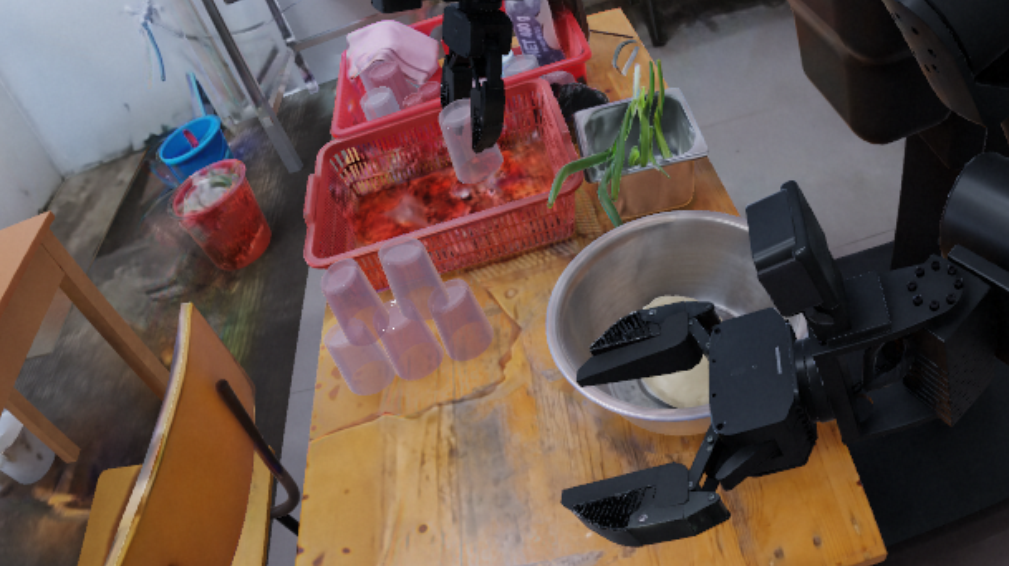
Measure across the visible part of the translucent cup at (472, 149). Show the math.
Physical size ≈ 10.4 cm
Edge pixels: (453, 102), (485, 180)
Size in the image = sqrt((485 - 453)^2 + (180 - 102)^2) = 84 px
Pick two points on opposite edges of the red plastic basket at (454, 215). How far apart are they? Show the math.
Physical size ≈ 39.0 cm
Edge pixels: (306, 228), (574, 150)
Size in the image = sqrt((574 - 306)^2 + (228 - 150)^2) = 279 px
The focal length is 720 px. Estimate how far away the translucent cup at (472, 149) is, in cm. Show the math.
Depth = focal length * physical size / size in the image = 720 * 10.4 / 84 = 89.1 cm
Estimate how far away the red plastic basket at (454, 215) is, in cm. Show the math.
Depth = focal length * physical size / size in the image = 720 * 39.0 / 279 = 100.6 cm
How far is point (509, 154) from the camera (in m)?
1.160
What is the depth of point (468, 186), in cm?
113.4
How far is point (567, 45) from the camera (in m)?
1.247
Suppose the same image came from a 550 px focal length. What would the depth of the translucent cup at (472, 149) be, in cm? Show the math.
Depth = focal length * physical size / size in the image = 550 * 10.4 / 84 = 68.1 cm
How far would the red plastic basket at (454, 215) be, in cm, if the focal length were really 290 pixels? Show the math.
Depth = focal length * physical size / size in the image = 290 * 39.0 / 279 = 40.5 cm
